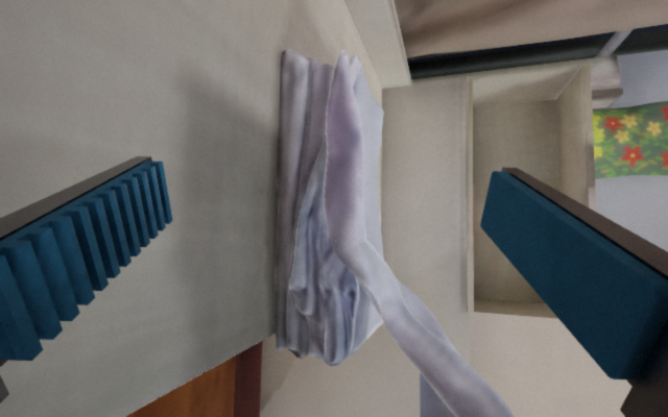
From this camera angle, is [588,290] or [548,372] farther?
[548,372]

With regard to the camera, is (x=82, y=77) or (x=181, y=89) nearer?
(x=82, y=77)

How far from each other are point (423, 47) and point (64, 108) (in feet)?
3.02

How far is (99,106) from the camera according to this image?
21.0 centimetres

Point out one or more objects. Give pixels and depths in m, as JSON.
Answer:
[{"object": "pale cloth", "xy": [391, 300], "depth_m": 0.196}]

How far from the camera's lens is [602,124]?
1031mm

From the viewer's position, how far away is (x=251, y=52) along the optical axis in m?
0.37

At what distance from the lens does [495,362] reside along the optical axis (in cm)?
98.0

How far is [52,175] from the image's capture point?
18.5 cm

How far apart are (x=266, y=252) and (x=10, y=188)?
25.6 centimetres

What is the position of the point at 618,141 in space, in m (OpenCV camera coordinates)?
(0.828, -0.196, 1.011)

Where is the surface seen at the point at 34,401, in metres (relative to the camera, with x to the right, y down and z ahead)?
(-0.152, 0.098, 0.176)

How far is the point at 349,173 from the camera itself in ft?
0.68

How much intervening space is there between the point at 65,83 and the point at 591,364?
119.3 centimetres

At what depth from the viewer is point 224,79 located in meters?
0.33

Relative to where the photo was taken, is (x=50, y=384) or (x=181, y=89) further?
(x=181, y=89)

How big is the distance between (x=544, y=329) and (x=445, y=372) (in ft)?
3.12

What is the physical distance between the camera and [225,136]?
33.0 cm
